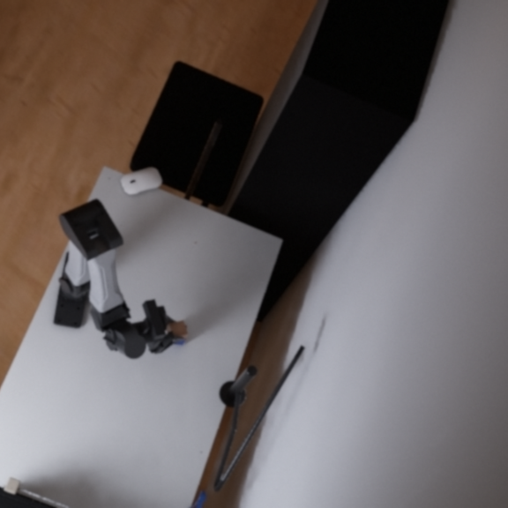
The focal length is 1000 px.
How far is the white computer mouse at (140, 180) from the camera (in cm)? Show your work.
Actual span ≈ 10.2 cm
Opposite edges: (123, 186), (159, 175)
Span in the image = √((159 − 123)² + (186 − 175)²) = 38 px
Depth = focal length × actual span ÷ span in the image = 1000 × 10.2 ÷ 38 = 268.4 cm
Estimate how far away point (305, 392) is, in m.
2.24
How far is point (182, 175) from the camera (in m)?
2.99
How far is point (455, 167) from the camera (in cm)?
175.6
